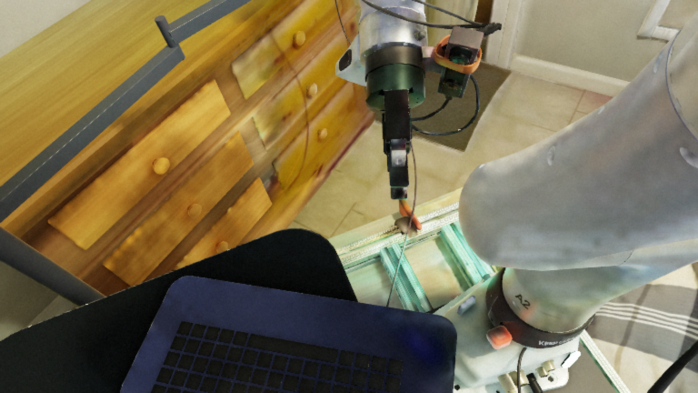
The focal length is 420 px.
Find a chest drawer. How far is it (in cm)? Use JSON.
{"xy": [153, 251], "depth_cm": 117.1}
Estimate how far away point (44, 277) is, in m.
0.574
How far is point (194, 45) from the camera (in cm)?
105.0
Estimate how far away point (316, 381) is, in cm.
48.0
